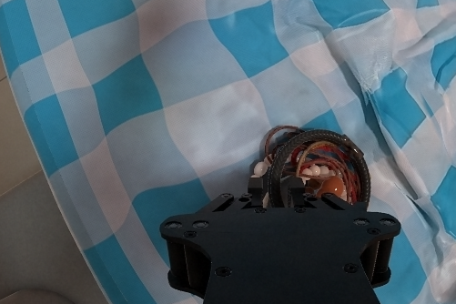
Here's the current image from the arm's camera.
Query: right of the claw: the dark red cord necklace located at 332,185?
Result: Yes
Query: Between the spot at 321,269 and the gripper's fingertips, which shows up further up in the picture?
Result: The gripper's fingertips are further up in the picture.
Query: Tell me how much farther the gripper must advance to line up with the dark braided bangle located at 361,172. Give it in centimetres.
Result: The dark braided bangle located at 361,172: 2.9 centimetres.
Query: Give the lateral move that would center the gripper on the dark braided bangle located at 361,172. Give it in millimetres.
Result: About 62 millimetres right, I think.
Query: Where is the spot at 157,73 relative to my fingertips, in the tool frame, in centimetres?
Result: You'd move 7.9 centimetres left, 7.1 centimetres up and 3.1 centimetres forward.
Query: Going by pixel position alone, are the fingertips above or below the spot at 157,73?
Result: The fingertips appear below the spot at 157,73 in the picture.
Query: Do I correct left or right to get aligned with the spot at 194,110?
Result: From what I can see, left.
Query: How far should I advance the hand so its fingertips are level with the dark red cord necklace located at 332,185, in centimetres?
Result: Around 1.1 centimetres to go.
